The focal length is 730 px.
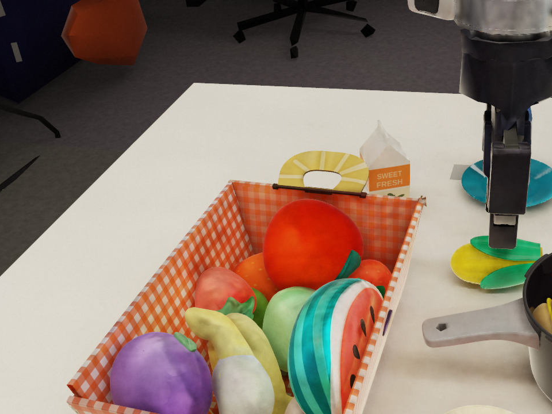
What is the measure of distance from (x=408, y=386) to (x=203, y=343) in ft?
0.54

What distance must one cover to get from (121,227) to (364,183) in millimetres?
302

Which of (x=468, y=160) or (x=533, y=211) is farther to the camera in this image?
(x=468, y=160)

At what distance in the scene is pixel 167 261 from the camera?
55.9 cm

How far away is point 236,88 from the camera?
1.05 metres

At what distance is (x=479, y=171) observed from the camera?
0.78m

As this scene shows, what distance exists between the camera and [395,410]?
53.6 cm

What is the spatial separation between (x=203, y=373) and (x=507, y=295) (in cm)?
29.6

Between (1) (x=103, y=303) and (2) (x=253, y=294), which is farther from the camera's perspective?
(1) (x=103, y=303)

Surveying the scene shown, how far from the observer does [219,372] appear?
483 mm

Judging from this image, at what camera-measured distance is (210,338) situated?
51.0 centimetres

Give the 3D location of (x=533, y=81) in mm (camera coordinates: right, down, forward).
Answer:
(188, -91, 525)

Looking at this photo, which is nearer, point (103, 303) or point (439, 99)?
point (103, 303)

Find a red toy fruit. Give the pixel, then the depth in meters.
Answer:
(294, 241), 0.560 meters

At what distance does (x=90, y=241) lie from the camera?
2.534 feet

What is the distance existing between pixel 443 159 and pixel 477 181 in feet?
0.21

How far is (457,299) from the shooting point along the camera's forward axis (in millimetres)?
625

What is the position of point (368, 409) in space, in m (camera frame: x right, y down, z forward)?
(0.069, 0.151, 0.541)
